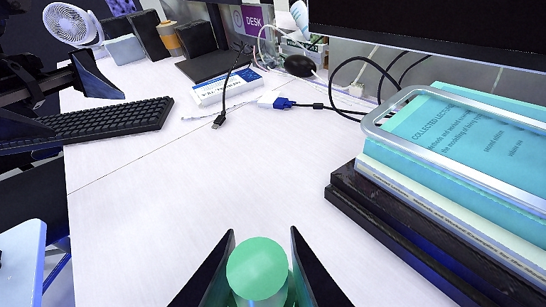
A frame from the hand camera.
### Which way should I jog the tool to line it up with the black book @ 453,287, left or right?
I'm going with right.

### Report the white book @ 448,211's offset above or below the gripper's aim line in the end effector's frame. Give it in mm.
It's 65 mm down.

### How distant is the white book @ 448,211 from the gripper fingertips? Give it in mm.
210 mm in a straight line.

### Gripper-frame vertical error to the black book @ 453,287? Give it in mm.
It's 127 mm down.

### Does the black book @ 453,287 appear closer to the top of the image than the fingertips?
No.

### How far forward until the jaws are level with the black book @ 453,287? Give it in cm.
Estimated 5.6 cm.

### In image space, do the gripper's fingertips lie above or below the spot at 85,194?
In the photo, the gripper's fingertips are below the spot at 85,194.

